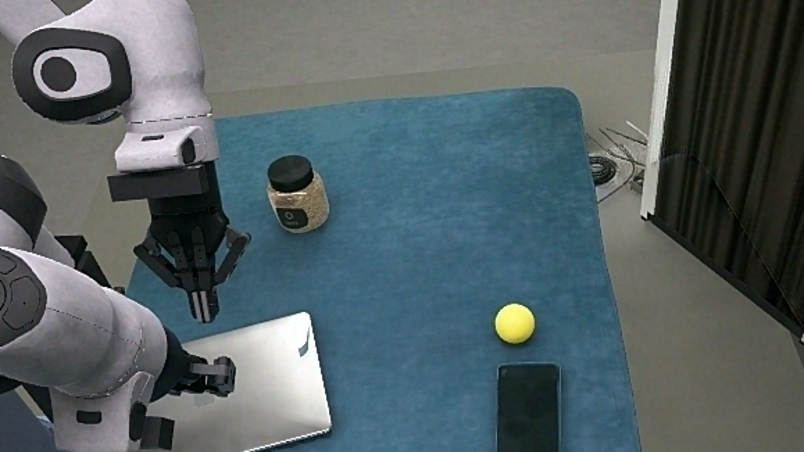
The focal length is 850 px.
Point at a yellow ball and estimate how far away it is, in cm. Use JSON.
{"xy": [511, 323], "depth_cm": 108.8}
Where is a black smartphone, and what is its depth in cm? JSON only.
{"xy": [524, 413], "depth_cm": 103.7}
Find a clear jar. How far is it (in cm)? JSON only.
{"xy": [304, 204], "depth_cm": 126.3}
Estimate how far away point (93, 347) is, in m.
0.603
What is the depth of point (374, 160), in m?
1.412
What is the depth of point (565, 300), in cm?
116.5
